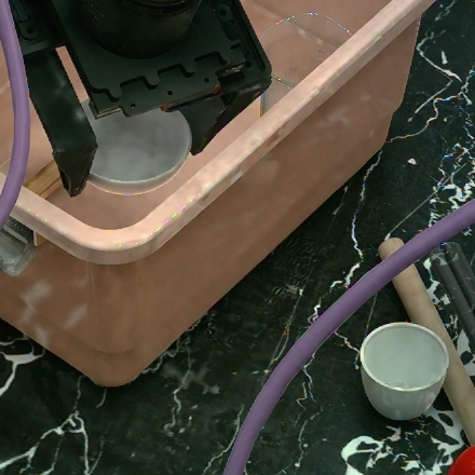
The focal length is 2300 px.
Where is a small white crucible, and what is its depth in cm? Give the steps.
Pixel: (393, 378)
Edges: (404, 323), (404, 419)
Size in the image = 419 - 323 = 96 px
Actual size ~ 5.0 cm
Distance from the camera = focal length * actual size / size in the image = 2300 * 5.0 / 96 = 119.8 cm
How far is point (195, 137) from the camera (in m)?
1.185
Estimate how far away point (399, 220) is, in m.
1.295
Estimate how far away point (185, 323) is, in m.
1.220
